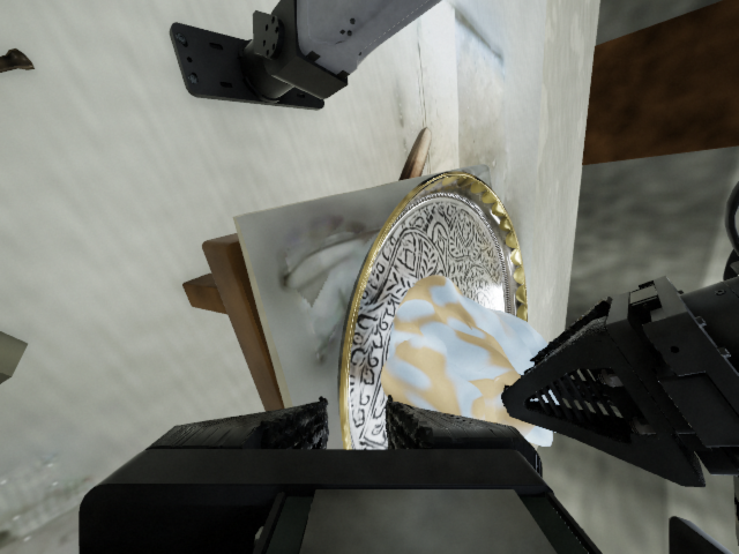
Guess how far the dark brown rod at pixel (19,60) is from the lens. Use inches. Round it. 9
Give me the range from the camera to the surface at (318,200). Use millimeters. 165
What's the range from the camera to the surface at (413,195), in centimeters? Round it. 18
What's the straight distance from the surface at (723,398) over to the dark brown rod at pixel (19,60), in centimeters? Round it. 50
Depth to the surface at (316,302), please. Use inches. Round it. 6
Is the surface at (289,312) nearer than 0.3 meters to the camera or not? Yes.
